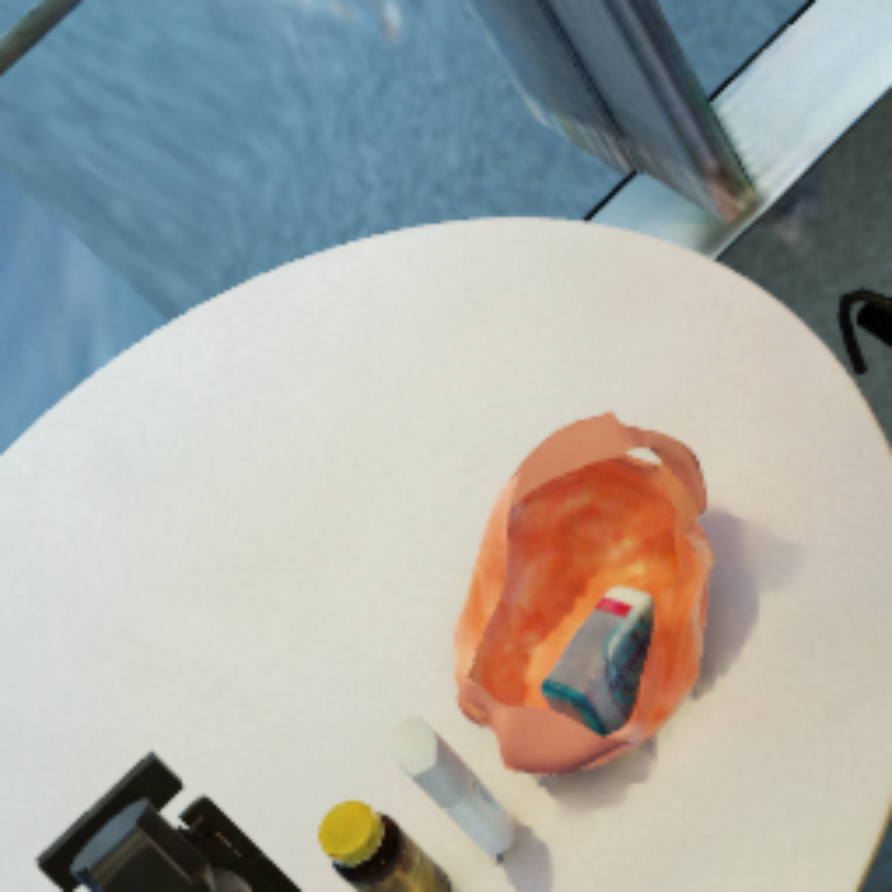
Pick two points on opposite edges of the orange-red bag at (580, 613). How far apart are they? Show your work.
Actual size ~ 24.6 cm
Opposite edges: (562, 772), (605, 413)
Size in pixels = sqrt((605 - 562)**2 + (772 - 413)**2) = 362 px
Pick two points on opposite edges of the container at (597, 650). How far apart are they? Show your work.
Actual size ~ 5.3 cm
Opposite edges: (574, 634), (639, 678)
Size in pixels = sqrt((639 - 574)**2 + (678 - 634)**2) = 78 px
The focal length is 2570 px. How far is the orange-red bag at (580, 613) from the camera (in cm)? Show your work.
Distance from the camera = focal length * actual size / size in pixels = 2570 * 24.6 / 362 = 174.6 cm
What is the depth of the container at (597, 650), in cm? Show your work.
Distance from the camera = focal length * actual size / size in pixels = 2570 * 5.3 / 78 = 174.6 cm
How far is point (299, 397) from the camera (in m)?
2.028
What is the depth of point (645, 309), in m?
1.943
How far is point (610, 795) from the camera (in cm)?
170.7
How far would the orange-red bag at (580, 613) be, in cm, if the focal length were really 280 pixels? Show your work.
Distance from the camera = focal length * actual size / size in pixels = 280 * 24.6 / 362 = 19.0 cm
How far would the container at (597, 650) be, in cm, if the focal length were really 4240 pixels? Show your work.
Distance from the camera = focal length * actual size / size in pixels = 4240 * 5.3 / 78 = 288.1 cm
